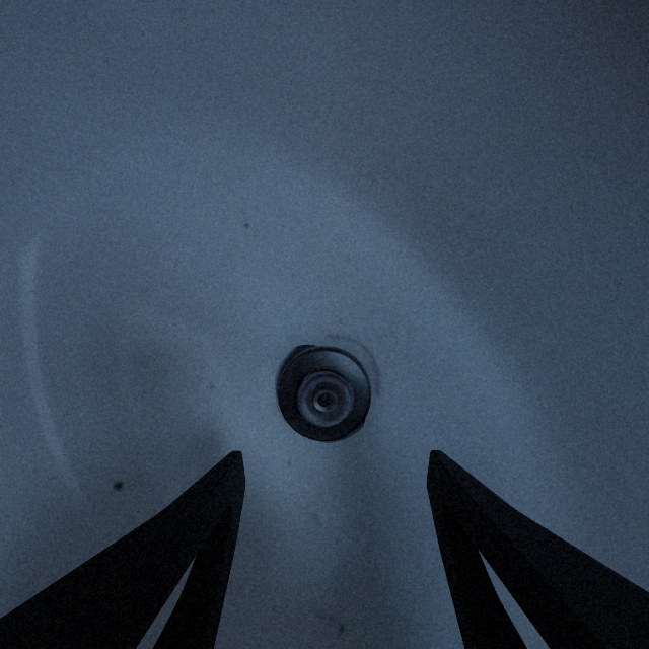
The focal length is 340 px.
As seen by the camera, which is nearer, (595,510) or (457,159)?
(457,159)

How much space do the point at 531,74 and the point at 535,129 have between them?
0.012 m

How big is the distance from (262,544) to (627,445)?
15.7 centimetres

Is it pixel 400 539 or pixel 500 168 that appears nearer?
pixel 500 168

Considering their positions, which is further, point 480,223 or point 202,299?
point 202,299

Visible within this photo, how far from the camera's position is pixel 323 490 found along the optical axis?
181 mm

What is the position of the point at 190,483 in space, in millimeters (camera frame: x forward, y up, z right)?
(166, -77, -65)

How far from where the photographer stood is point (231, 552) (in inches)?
3.68

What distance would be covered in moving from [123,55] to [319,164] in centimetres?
8.1

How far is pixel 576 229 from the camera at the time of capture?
9.3cm

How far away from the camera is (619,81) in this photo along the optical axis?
2.66 inches

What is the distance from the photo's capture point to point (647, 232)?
0.265 ft

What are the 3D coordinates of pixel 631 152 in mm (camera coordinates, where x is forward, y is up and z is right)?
(74, 37, 66)

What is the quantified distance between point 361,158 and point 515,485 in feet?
0.510

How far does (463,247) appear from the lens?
13.0cm

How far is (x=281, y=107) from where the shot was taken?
0.133 m

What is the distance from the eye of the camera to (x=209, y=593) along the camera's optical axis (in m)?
0.082
